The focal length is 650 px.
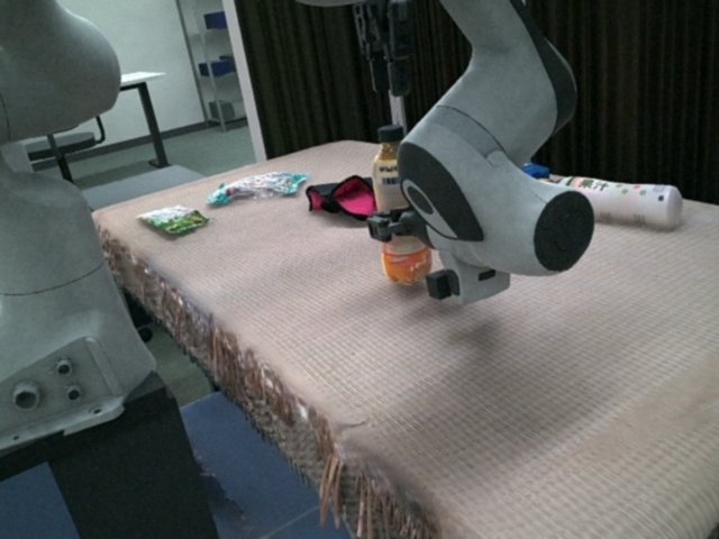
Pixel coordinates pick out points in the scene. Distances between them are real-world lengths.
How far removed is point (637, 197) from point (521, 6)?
1.678ft

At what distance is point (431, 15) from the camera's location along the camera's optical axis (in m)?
1.711

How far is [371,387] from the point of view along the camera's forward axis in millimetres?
676

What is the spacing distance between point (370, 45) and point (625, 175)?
0.897 m

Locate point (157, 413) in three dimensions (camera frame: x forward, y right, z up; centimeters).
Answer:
(72.1, -22.4, -16.0)

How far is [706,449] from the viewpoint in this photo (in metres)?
0.524

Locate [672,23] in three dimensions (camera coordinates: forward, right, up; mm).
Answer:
(1278, 616, 485)

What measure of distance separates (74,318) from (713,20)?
48.55 inches

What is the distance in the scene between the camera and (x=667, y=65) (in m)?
1.312

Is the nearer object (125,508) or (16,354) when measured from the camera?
(16,354)

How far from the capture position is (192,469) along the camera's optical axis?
2.505 feet

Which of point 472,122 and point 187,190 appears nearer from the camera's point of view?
point 472,122

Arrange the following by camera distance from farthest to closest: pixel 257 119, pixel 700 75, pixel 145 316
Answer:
pixel 145 316, pixel 257 119, pixel 700 75

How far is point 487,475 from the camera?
53.4 centimetres

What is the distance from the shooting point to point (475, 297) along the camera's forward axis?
69.4cm

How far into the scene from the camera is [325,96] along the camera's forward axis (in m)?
2.005

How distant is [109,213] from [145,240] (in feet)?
0.931
